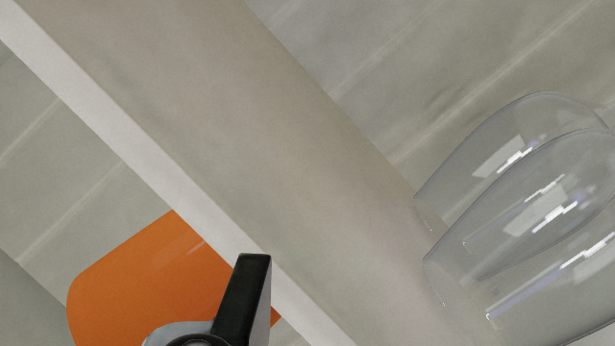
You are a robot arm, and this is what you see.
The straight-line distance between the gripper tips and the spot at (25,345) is seventeen inches.
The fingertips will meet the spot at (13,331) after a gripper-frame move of ten inches to the left, eight inches down and eleven inches forward.
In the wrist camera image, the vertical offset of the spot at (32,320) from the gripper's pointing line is eight inches down.
